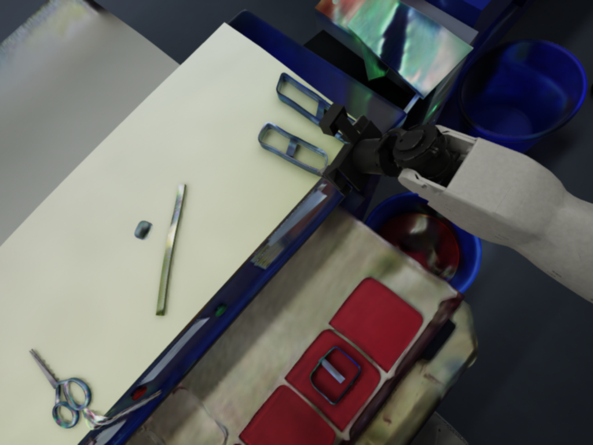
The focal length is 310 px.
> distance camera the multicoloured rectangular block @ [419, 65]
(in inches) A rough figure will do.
approx. 32 in
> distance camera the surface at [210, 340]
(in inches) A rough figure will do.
approx. 34 in
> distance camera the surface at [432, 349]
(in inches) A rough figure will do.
approx. 36 in
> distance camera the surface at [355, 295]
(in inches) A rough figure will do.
approx. 38 in
